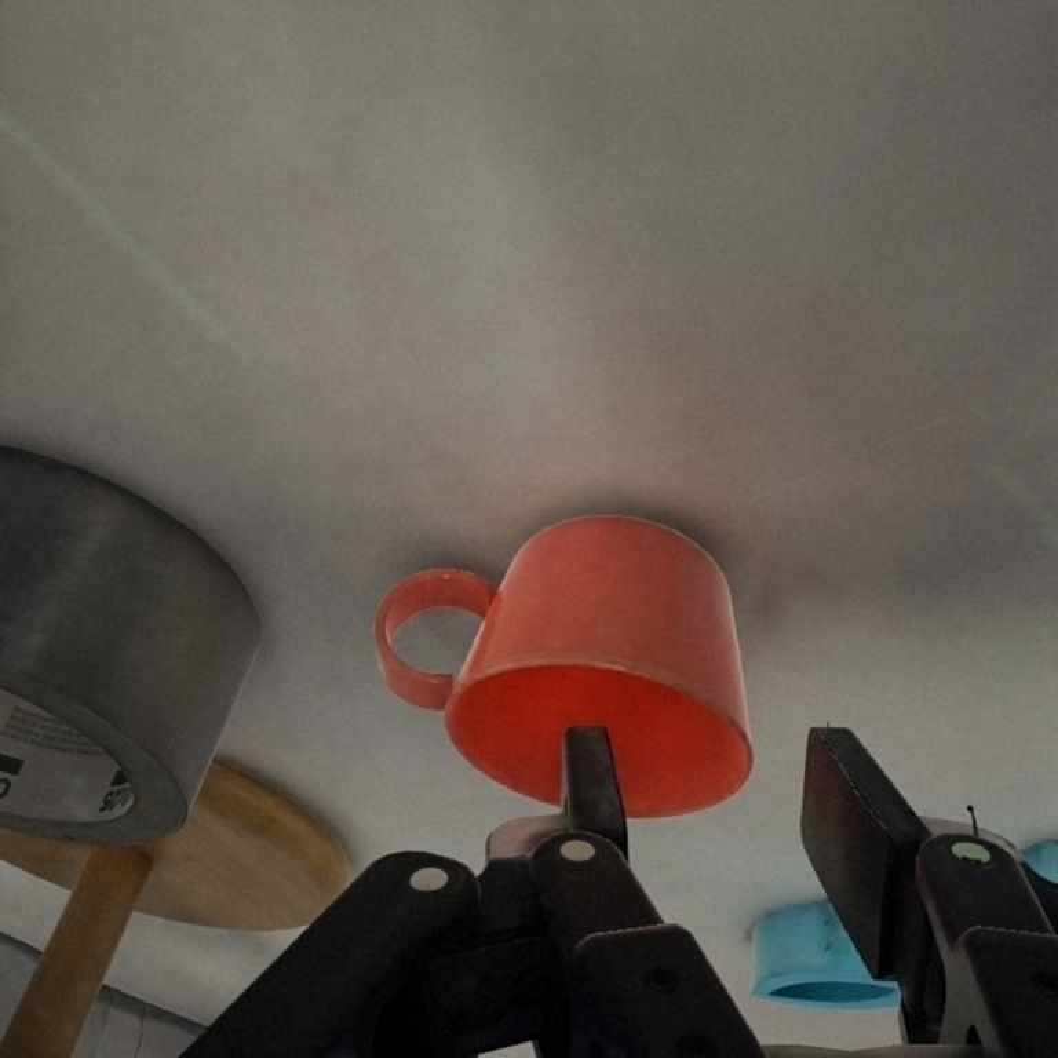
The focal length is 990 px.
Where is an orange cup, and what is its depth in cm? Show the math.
Pixel: (569, 606)
Endpoints: (406, 702), (738, 648)
Apparent span = √((738 − 406)² + (702 − 648)²) = 336 px
True span ≈ 6.5 cm
Depth = focal length × true span ÷ apparent span = 990 × 6.5 ÷ 336 = 19.2 cm
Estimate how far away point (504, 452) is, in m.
0.193
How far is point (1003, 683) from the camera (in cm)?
22.1
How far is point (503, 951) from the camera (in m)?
0.113
